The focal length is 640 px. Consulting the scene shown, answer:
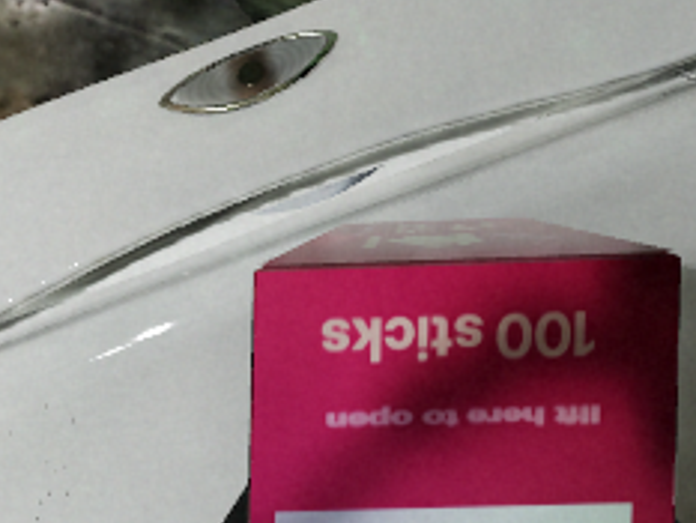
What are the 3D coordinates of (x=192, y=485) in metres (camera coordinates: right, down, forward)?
(-0.066, 0.097, 0.306)

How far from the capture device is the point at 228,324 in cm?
29.8

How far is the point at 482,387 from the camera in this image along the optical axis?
0.10 m

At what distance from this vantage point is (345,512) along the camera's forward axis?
0.357 feet

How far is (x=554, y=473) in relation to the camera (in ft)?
0.34

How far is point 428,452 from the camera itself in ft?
0.35

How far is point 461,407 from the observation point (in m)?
0.10

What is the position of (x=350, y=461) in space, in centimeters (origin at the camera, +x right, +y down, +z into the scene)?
(0.1, 3.2, 10.8)

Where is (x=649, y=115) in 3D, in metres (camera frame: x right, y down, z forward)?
(0.139, -0.067, 0.276)

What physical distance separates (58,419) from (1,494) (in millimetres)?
41

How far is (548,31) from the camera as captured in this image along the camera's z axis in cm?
30.3

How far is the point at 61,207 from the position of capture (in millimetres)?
337

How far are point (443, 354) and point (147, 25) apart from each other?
4.082ft

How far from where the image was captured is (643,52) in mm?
283
